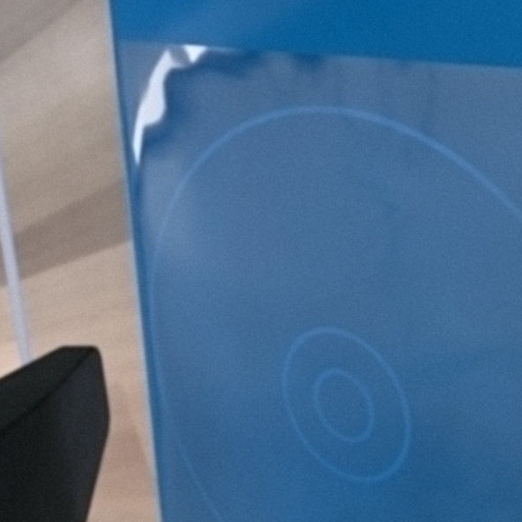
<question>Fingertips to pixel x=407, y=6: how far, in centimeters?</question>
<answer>8.1</answer>
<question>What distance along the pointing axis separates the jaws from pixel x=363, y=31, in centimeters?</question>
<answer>8.1</answer>
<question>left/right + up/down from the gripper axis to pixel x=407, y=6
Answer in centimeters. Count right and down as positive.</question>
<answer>0.6, -2.9</answer>
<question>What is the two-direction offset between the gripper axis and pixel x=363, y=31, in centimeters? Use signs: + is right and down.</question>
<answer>-0.1, -2.4</answer>
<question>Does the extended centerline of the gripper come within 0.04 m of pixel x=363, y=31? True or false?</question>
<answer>true</answer>
